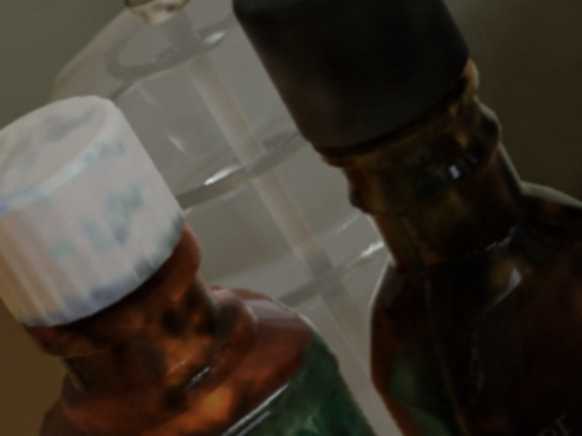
camera-nearest of the surface at (517, 93) and the surface at (425, 330): the surface at (425, 330)
d(the surface at (238, 399), the surface at (425, 330)): 3cm
depth at the surface at (334, 57): 39cm
point-to-point distance the surface at (83, 188)–the surface at (517, 93): 15cm
distance from the surface at (334, 57) to the surface at (129, 135): 3cm
camera range to the surface at (238, 399): 41cm
the surface at (129, 135) camera distance: 40cm
